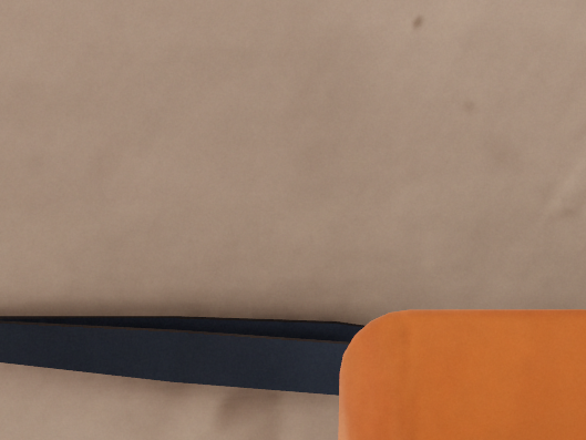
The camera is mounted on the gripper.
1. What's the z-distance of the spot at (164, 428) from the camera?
About 0.259 metres.
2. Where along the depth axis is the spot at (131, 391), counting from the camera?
About 0.255 metres.
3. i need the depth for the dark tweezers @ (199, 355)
About 0.248 metres.
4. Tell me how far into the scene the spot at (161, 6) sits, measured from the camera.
About 0.235 metres.
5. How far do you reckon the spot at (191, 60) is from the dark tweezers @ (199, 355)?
About 0.045 metres.
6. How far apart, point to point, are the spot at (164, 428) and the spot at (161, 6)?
About 0.069 metres.
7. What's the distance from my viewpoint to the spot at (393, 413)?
About 0.143 metres.
